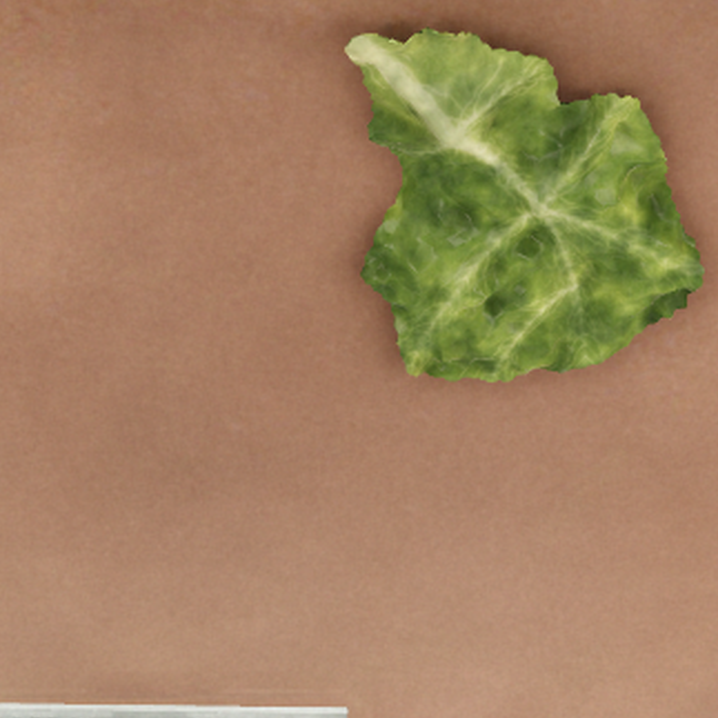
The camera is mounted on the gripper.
The z-distance from the camera to the spot at pixel (3, 394) is 24.3 inches.
The z-distance from the camera to the green lettuce leaf at (539, 232) is 22.6 inches.
The z-distance from the camera to the spot at pixel (350, 385) is 24.5 inches.
The z-distance from the camera to the spot at pixel (601, 76) is 21.8 inches.
The z-distance from the camera to the spot at pixel (105, 145) is 22.0 inches.
The z-distance from the camera to the spot at pixel (181, 170) is 22.3 inches.
